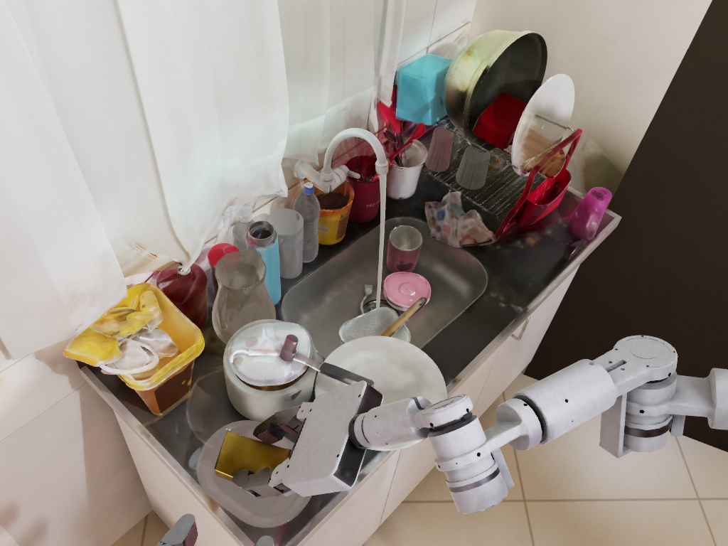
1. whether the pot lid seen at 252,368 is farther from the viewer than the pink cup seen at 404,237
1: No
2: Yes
1
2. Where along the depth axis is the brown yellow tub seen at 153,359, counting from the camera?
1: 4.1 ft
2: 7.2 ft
1
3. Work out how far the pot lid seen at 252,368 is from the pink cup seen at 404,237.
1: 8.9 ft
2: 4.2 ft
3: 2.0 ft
3
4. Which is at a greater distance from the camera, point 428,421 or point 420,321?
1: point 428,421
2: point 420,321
2
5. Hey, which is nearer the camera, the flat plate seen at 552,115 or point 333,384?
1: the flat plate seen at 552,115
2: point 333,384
2
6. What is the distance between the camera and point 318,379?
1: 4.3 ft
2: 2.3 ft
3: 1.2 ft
1
